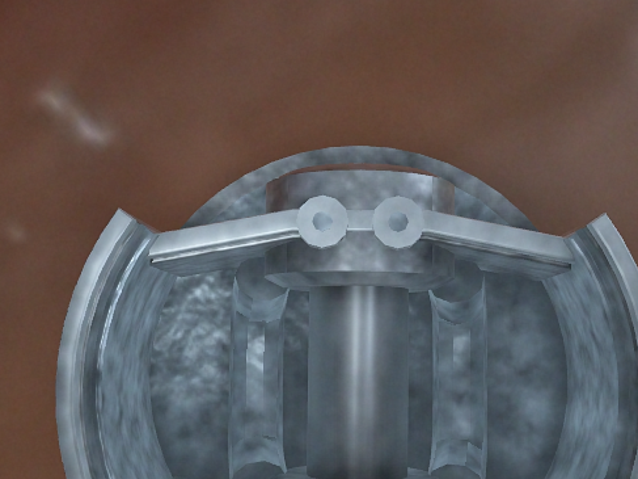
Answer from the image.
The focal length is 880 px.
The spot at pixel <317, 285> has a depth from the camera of 3.2 in.
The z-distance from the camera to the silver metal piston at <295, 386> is 3.6 in.
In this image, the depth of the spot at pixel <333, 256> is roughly 3.1 in.
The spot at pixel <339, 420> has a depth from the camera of 3.2 in.
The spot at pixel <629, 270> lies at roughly 2.8 in from the camera.
